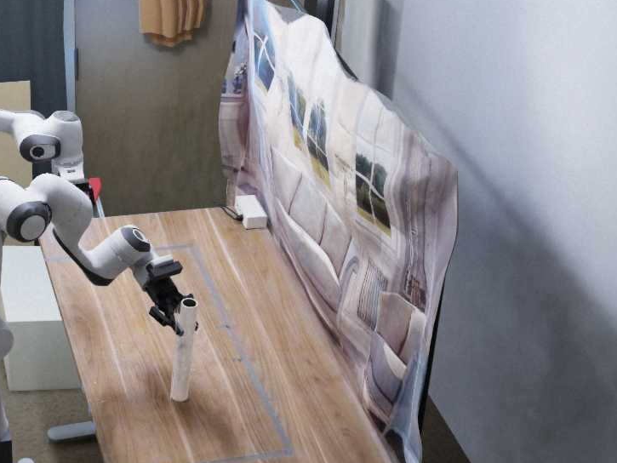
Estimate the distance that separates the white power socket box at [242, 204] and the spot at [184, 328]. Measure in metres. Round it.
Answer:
around 1.1m
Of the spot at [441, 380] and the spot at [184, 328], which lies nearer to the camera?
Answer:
the spot at [184, 328]
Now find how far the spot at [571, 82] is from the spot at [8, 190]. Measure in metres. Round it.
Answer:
around 1.7m
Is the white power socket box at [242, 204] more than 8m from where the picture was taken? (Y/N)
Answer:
N
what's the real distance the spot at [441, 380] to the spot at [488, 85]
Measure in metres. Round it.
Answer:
around 1.2m
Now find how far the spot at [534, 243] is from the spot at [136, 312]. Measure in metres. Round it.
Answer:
around 1.3m
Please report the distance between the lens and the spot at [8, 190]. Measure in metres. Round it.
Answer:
around 3.6m
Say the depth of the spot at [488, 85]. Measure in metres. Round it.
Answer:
around 4.9m
